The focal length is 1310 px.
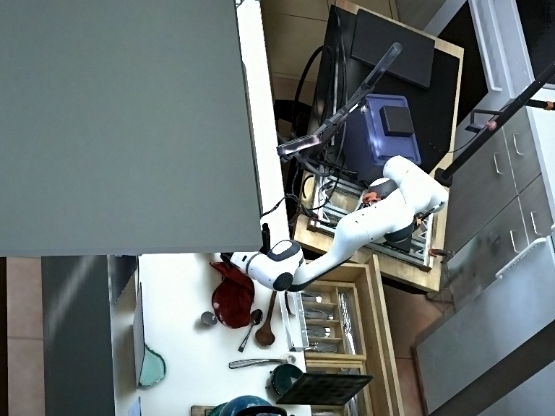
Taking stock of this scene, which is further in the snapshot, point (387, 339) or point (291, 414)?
point (387, 339)

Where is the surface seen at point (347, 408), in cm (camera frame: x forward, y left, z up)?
(445.9, -24.0, -68.3)

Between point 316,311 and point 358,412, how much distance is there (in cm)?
39.1

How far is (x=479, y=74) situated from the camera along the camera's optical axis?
5.699m

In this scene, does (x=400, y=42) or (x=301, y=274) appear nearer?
(x=301, y=274)

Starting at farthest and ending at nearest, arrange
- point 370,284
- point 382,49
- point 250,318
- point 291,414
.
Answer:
1. point 382,49
2. point 370,284
3. point 250,318
4. point 291,414

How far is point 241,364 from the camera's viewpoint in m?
4.213

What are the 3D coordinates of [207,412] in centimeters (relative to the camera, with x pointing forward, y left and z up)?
(407.0, 21.7, -63.4)

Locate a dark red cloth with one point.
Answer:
[227, 305]

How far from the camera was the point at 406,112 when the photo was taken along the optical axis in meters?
4.917

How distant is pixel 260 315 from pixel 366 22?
161.7 centimetres

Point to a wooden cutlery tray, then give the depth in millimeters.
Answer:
[334, 291], 4684 millimeters

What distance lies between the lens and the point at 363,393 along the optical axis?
177.61 inches

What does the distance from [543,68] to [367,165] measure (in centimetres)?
104.3

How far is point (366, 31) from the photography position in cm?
537.7

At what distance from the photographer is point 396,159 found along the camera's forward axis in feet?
15.074

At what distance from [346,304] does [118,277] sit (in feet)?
3.146

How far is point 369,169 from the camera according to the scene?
191.21 inches

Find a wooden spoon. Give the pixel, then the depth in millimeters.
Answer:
[261,334], 4296 millimeters

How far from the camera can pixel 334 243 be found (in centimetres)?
425.7
